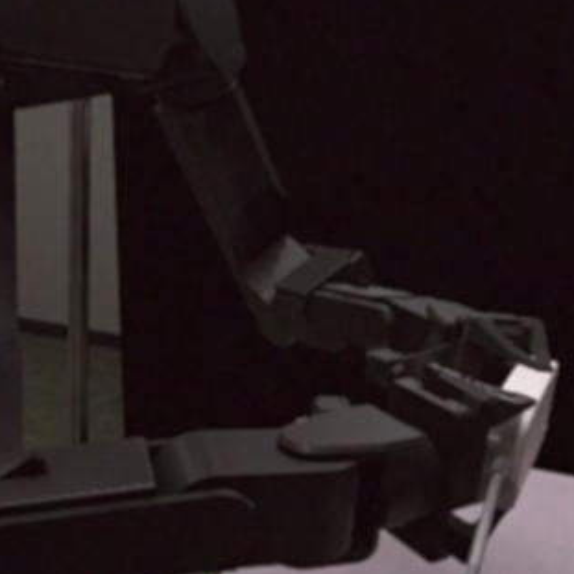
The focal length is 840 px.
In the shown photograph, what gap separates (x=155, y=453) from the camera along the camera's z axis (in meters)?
0.480

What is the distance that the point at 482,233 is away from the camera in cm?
190.0

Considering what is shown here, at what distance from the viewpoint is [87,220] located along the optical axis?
6.857 feet

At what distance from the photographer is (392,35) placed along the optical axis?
6.222 ft

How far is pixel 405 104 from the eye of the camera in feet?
6.286

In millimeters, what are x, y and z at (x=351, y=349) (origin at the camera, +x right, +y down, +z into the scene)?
(171, 164, 2146)

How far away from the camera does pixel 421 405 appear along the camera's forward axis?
20.04 inches

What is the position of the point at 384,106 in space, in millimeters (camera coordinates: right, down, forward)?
(231, -414, 1947)

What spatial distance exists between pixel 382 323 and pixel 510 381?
0.238 m

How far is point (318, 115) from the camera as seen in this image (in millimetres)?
1976

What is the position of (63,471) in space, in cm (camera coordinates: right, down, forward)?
(-11.3, 9.5, 43.3)

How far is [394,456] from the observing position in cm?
46.7

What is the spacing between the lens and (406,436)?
0.476 meters
